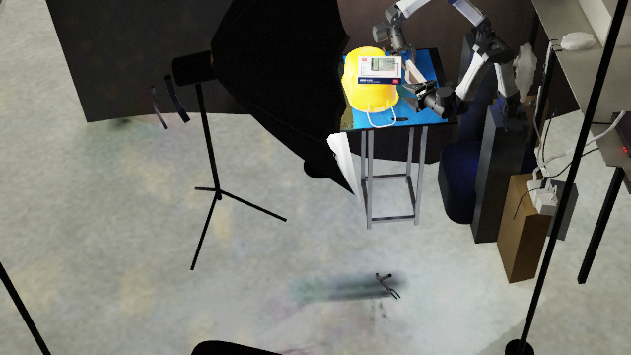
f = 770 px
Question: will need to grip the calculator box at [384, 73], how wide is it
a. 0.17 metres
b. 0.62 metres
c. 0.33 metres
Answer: a

